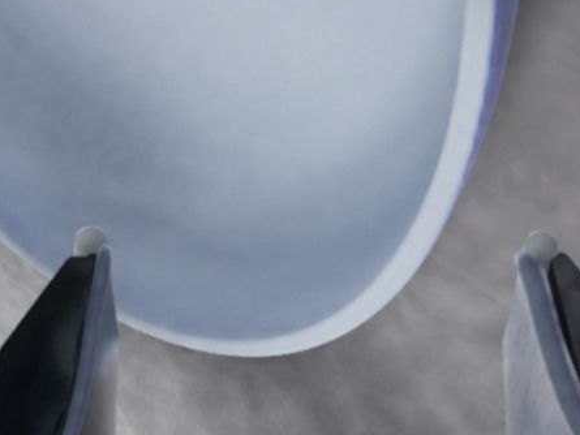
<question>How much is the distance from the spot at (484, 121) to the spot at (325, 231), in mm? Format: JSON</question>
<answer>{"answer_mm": 63}</answer>
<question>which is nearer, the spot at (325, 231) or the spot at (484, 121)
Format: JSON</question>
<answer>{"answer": "spot at (484, 121)"}</answer>
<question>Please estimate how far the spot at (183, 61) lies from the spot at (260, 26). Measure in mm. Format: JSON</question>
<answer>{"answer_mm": 25}</answer>
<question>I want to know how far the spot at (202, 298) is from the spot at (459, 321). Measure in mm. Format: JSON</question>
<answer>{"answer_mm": 44}</answer>
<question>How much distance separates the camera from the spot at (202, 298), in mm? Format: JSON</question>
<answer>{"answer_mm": 207}</answer>
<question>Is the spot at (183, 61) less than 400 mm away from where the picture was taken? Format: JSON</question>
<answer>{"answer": true}</answer>
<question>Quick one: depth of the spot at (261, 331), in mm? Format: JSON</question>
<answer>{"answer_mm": 185}</answer>
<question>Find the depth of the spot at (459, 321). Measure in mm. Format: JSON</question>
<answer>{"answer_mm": 193}</answer>
